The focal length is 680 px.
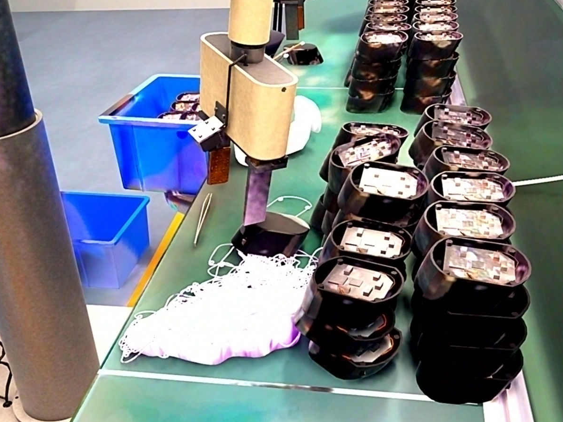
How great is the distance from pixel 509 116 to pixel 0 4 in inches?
32.91

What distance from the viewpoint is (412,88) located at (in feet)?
3.896

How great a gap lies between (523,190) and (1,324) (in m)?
0.875

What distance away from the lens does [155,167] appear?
159.4 centimetres

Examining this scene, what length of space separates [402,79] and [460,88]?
129 mm

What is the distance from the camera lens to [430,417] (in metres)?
0.591

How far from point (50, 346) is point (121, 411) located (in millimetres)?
624

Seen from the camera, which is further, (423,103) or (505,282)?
(423,103)

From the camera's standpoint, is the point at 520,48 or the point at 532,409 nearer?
the point at 532,409

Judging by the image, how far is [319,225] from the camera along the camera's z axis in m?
0.855

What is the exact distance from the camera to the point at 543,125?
3.748 ft

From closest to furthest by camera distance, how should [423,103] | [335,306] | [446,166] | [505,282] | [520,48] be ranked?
[505,282] → [335,306] → [446,166] → [423,103] → [520,48]

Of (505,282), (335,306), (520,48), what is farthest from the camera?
(520,48)

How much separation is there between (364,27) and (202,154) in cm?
47.5

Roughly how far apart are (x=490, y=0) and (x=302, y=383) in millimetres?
1629

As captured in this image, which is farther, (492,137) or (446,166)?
(492,137)

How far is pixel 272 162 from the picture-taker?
0.706 meters

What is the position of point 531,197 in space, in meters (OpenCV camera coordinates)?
(0.340, -0.018, 0.928)

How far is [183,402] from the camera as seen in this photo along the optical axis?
620 mm

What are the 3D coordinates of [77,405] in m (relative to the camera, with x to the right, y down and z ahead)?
(-0.379, 0.361, 1.261)

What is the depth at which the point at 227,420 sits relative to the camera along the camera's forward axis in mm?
599

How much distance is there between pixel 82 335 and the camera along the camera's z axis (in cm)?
122.8

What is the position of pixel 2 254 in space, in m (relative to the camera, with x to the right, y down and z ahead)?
(-0.445, 0.070, 1.078)
